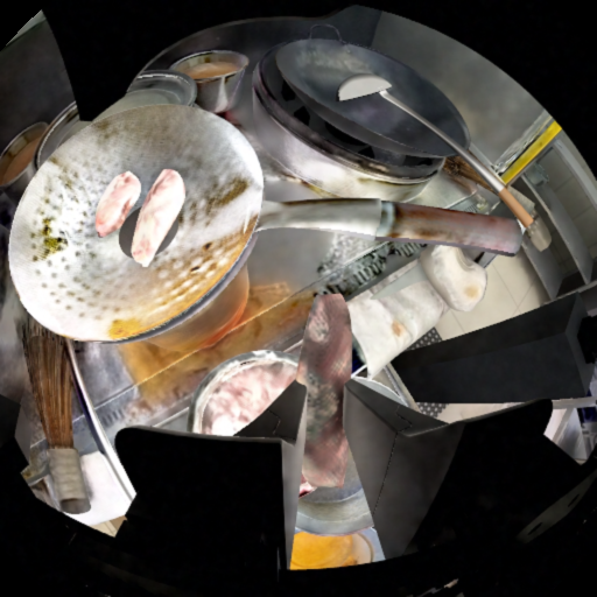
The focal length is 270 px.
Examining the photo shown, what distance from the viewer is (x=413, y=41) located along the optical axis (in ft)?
1.63

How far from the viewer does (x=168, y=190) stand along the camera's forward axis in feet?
0.67

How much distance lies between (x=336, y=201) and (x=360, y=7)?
2.910 feet

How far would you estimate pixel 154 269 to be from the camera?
203 millimetres

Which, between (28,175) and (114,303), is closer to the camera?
(114,303)

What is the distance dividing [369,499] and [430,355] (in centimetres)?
75.4

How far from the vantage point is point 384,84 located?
0.41 metres

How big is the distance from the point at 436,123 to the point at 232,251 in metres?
0.62

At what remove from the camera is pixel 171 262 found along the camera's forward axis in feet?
0.68

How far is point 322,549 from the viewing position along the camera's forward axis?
399 millimetres

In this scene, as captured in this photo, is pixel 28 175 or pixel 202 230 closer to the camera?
pixel 202 230

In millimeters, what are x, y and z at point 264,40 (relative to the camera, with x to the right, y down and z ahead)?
(-93, -701, 478)

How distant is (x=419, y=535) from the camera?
0.130 ft

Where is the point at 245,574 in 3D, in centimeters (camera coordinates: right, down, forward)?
(-0.8, 4.2, 2.4)

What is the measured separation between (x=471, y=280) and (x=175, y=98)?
0.59 metres

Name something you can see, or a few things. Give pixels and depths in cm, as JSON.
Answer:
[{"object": "perforated skimmer", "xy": [70, 286], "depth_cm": 16.7}, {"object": "steel ladle", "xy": [356, 83], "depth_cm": 41.6}, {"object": "wok brush", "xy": [49, 400], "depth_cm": 22.7}, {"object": "white cloth towel", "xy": [456, 281], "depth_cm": 34.1}]

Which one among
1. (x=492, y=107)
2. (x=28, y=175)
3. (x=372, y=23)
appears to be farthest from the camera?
(x=372, y=23)

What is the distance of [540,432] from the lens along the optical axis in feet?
0.12
